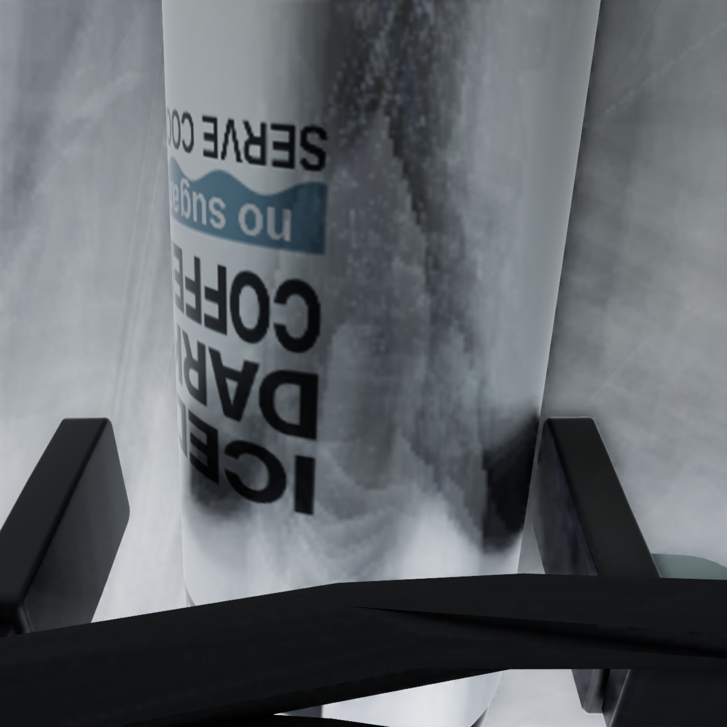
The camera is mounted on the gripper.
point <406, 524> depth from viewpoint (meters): 0.101
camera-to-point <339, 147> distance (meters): 0.084
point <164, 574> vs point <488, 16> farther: point <164, 574>
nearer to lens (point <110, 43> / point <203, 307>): point <203, 307>
